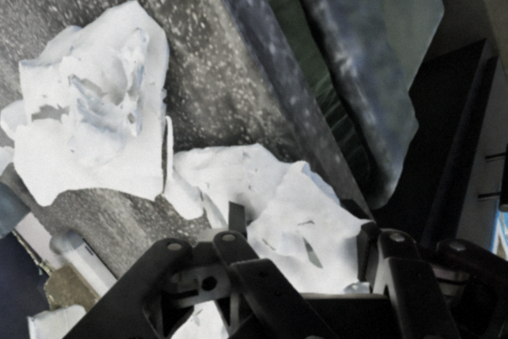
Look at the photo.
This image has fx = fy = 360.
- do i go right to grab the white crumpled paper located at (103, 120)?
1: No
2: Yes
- 1
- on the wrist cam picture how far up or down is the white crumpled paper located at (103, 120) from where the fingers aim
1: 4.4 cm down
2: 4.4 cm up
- 2
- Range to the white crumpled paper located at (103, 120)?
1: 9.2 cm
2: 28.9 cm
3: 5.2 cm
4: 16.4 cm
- 4
